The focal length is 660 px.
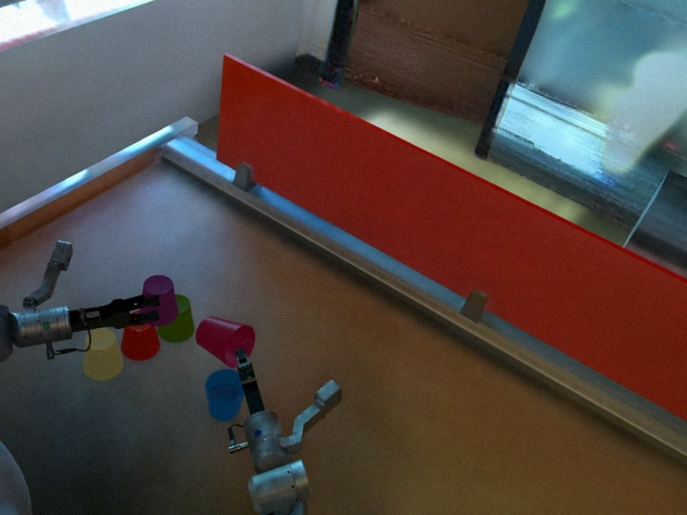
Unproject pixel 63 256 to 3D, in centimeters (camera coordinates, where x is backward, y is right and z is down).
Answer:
(-114.7, -48.6, -0.2)

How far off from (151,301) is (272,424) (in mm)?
303

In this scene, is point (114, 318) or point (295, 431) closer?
point (295, 431)

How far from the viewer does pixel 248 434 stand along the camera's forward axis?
1.042 metres

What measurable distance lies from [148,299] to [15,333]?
0.700ft

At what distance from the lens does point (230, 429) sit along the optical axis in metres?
1.065

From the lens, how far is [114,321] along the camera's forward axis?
115.0cm

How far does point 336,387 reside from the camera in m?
1.095

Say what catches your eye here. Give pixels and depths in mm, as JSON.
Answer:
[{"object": "yellow plastic cup", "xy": [106, 357], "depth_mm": 1268}, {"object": "blue plastic cup", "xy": [222, 386], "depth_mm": 1289}, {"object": "magenta plastic cup", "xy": [222, 347], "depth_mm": 1104}]

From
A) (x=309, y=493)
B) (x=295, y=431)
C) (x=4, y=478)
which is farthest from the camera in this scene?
(x=295, y=431)

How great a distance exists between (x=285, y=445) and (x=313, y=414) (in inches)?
2.78

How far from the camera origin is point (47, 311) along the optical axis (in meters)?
1.105

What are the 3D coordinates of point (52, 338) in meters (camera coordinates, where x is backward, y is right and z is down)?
(-1.101, -0.486, 0.135)

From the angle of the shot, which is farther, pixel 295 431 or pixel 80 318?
pixel 80 318

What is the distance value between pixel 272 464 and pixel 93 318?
39.8 centimetres

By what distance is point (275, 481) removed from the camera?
97.3cm

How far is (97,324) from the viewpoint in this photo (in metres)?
1.138

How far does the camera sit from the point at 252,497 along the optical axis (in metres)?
0.967
